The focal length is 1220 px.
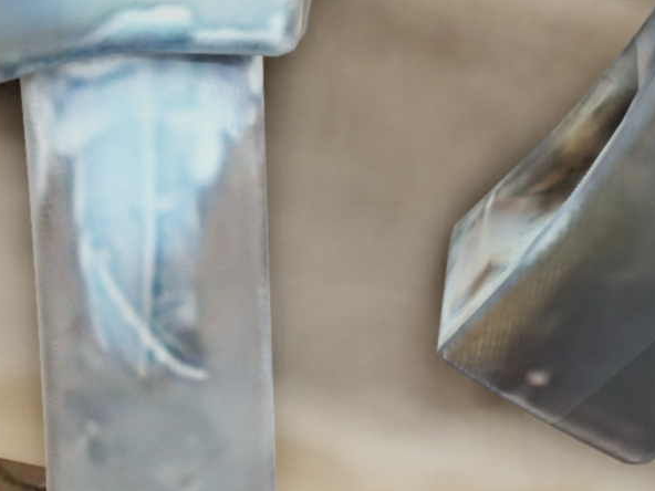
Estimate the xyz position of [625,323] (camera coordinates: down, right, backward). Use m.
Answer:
(0.013, 0.049, -0.202)

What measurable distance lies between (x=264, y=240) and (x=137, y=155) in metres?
0.027

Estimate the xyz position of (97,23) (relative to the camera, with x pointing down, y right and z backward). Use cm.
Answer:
(-3.5, -3.6, -19.2)

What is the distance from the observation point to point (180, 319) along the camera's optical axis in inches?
8.33

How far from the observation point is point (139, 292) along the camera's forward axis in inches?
8.27

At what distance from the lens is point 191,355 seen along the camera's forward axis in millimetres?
214

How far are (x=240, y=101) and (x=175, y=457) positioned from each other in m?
0.067

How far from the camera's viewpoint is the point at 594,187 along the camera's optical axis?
18.7cm

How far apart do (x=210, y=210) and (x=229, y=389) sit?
0.110 ft

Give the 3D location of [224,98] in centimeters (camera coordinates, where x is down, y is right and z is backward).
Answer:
(-2.4, -1.7, -20.0)

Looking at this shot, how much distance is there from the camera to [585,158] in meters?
0.209

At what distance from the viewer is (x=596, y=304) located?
200mm

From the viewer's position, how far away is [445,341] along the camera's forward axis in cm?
21.0

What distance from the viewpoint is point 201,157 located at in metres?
0.203

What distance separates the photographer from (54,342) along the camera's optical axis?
0.218 m

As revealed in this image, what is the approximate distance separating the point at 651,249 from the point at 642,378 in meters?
0.028

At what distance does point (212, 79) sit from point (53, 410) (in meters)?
0.071

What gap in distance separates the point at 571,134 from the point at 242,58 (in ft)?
0.186
